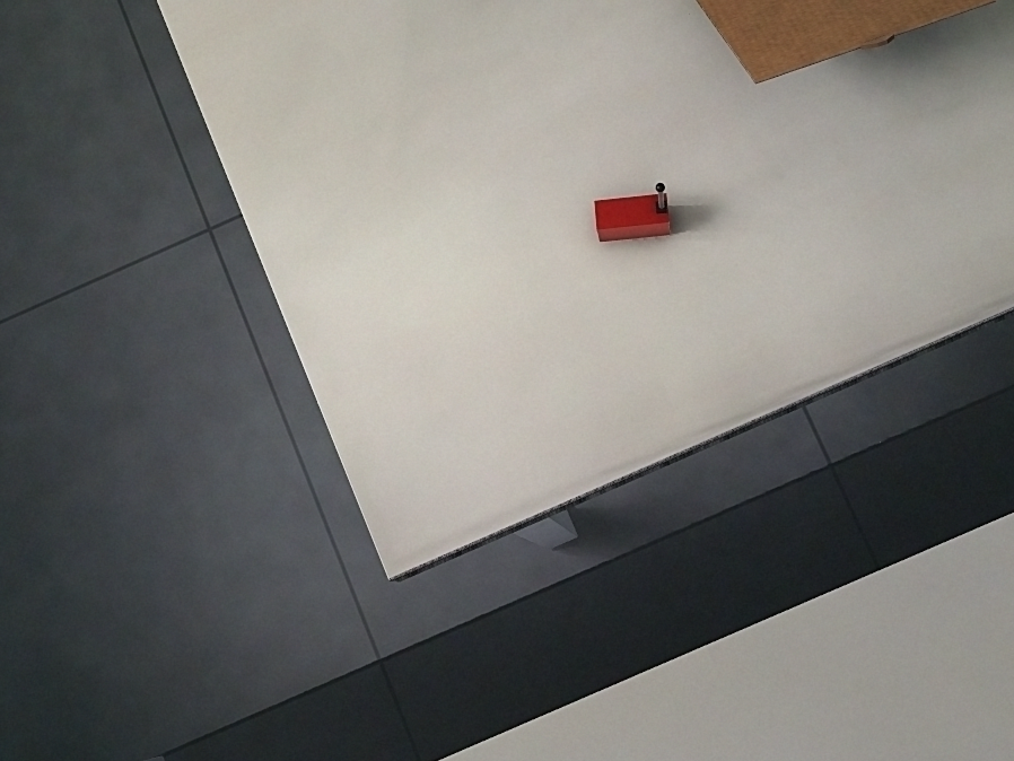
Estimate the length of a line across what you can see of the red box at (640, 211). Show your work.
Real size ~ 4.9 cm
Edge pixels: (595, 216), (668, 208)
Size in pixels = sqrt((668 - 595)**2 + (216 - 208)**2) = 73 px
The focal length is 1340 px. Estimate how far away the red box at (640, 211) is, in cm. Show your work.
Distance = focal length * real size / size in pixels = 1340 * 4.9 / 73 = 89.9 cm
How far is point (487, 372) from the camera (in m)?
0.905
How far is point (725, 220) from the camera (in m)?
0.905
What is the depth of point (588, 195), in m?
0.915
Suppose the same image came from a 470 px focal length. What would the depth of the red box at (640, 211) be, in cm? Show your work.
Distance = focal length * real size / size in pixels = 470 * 4.9 / 73 = 31.5 cm
